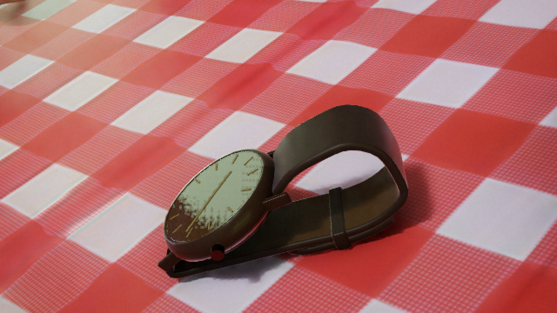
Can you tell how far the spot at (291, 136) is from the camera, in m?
About 0.222 m.

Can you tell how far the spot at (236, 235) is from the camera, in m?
About 0.210 m.

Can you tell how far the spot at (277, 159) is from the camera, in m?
About 0.222 m.

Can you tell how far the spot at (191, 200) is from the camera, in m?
About 0.231 m.

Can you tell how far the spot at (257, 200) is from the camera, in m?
About 0.212 m.

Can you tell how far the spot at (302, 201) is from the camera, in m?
About 0.237 m.

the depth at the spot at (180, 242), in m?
About 0.217 m.

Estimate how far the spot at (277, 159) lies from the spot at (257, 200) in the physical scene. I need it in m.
About 0.015 m.

